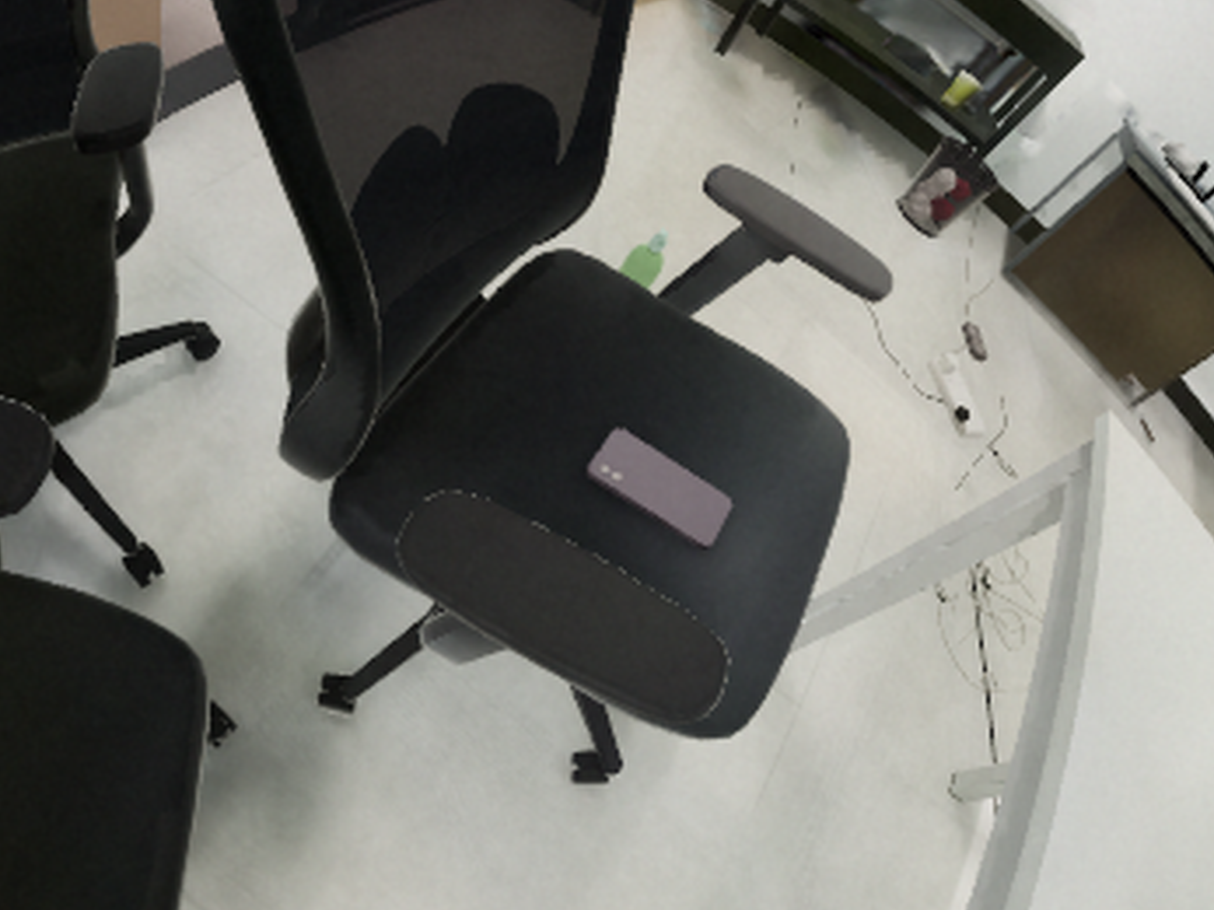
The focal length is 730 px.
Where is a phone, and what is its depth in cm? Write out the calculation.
Position in the image: (687, 502)
Edge pixels: (598, 448), (720, 526)
Span in pixels = sqrt((720 - 598)**2 + (526 - 448)**2) = 145 px
Actual span ~ 14.7 cm
Distance = focal length * actual span / span in pixels = 730 * 14.7 / 145 = 74.0 cm
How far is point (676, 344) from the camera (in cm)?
84.1
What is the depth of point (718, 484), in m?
0.774
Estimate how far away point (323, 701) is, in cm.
88.8
